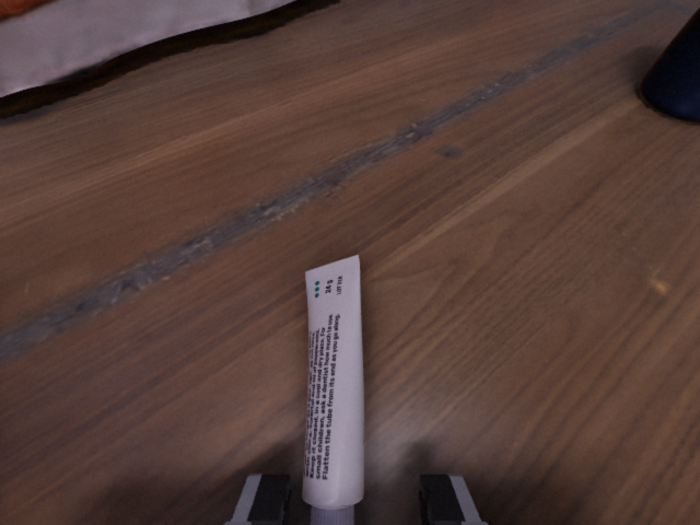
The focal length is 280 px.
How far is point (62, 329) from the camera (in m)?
0.148
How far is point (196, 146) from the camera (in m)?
0.212
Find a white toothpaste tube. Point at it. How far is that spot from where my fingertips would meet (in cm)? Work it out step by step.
Where the fingertips would meet: pixel (354, 483), depth ≈ 10.6 cm
White toothpaste tube: pixel (330, 422), depth ≈ 11.1 cm
Ahead = object depth − fingertip depth = 11.1 − 10.6 = 0.5 cm
Right of the fingertips ≈ -1.0 cm
Down from the fingertips ≈ -2.0 cm
Straight-line distance = √(ahead² + right² + down²) = √(0.5² + (-1.0)² + (-2.0)²) = 2.3 cm
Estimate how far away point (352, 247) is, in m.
0.175
